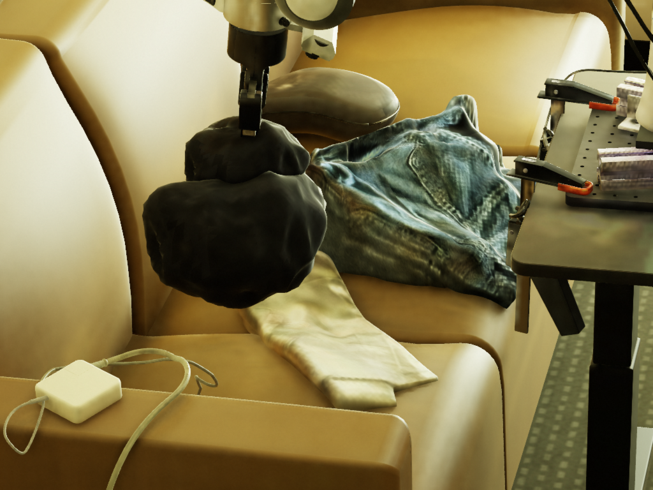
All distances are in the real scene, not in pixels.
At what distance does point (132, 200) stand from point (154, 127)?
12.8cm

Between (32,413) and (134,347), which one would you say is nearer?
(32,413)

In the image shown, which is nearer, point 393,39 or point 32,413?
point 32,413

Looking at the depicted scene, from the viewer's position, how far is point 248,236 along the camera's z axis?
307.4 centimetres

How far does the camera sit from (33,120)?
127.98 inches

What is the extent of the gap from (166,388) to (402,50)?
1.115 metres

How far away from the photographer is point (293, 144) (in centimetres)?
320.0

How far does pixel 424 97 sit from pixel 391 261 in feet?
2.033

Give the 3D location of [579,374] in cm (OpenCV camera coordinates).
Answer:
(42.2, 21.5, 412.5)

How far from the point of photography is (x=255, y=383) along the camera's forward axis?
10.801 ft

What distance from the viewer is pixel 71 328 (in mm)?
3196

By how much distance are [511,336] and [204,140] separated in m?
0.592

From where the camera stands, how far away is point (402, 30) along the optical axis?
4.323m

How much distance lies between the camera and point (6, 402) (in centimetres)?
284.0

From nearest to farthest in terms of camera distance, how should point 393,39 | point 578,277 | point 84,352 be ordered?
1. point 578,277
2. point 84,352
3. point 393,39

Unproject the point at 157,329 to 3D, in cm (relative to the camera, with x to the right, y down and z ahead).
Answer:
(-24.3, 12.2, 356.6)

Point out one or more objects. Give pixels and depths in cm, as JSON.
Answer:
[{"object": "white power adapter", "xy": [80, 381], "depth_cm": 282.5}, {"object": "white power cable", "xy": [185, 381], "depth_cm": 283.1}]

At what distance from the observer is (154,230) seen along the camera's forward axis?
3.126 metres
